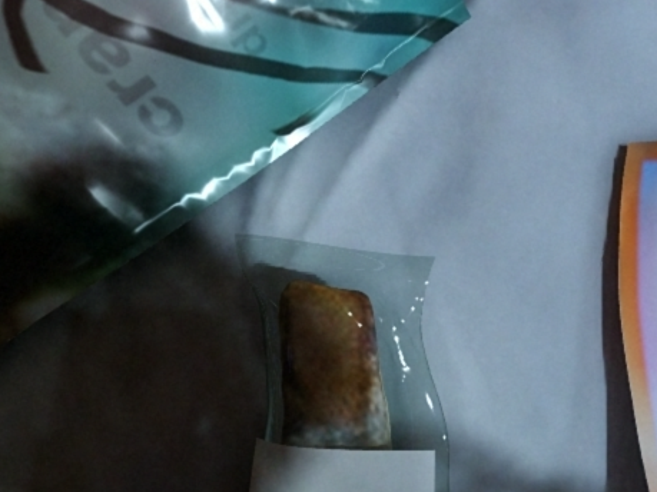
the wrapped snack at (378, 442) distance from lens: 13.0 cm
range to point (115, 255): 15.8 cm
depth of point (15, 255): 15.3 cm
estimated 3D distance, the wrapped snack at (378, 442) to point (570, 15): 12.9 cm
lens-to-point (570, 15) distance: 17.6 cm
lens-to-point (191, 436) distance: 16.7 cm
